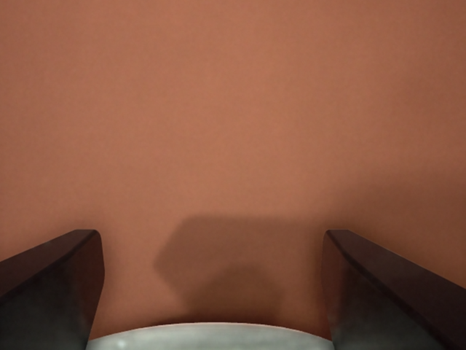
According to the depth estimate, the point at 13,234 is 4 inches from the camera.
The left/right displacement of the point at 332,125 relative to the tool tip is 1 inch to the right.
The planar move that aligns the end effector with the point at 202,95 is 0 inches to the left and 1 inch up.
